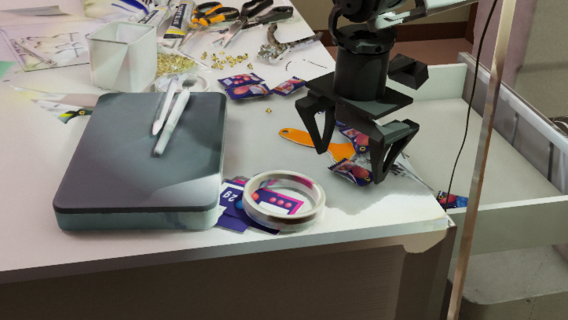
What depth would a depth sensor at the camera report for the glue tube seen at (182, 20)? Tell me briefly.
It's about 48.1 in away.
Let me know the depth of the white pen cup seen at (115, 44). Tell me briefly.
38.2 in from the camera.
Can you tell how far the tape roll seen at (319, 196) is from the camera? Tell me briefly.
Roughly 30.3 in.
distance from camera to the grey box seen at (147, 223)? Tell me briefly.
Roughly 28.6 in.
